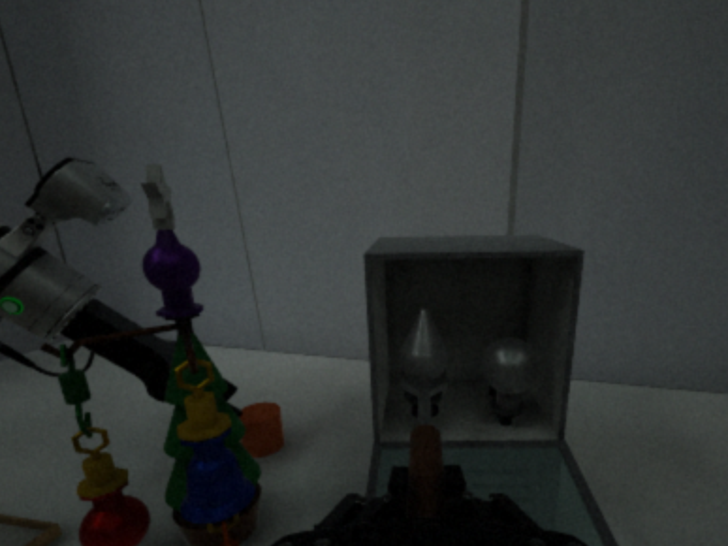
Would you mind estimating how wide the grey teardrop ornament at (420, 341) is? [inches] 1.2 in
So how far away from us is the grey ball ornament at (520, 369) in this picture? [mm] 280 mm
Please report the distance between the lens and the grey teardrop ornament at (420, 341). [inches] 10.6 in
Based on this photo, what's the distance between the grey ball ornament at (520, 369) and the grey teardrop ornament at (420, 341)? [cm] 7.0 cm
